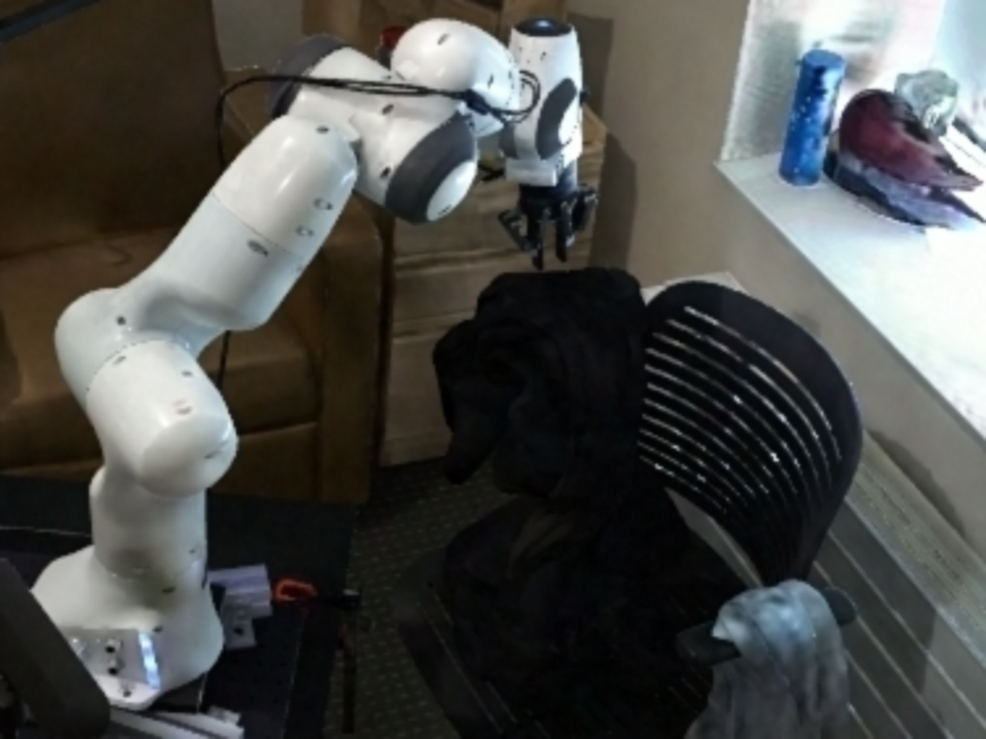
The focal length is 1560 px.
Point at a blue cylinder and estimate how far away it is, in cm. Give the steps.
Pixel: (808, 95)
Opposite edges: (801, 185), (822, 50)
Span in the image = √((822 − 801)² + (185 − 50)²) = 137 px
True span ≈ 22.9 cm
Distance = focal length × true span ÷ span in the image = 1560 × 22.9 ÷ 137 = 260.8 cm
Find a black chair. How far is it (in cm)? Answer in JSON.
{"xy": [788, 549], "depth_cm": 201.1}
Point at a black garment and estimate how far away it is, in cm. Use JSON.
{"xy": [578, 465], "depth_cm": 200.1}
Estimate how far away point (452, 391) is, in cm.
221.0
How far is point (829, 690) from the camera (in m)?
1.874
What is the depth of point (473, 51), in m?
1.494
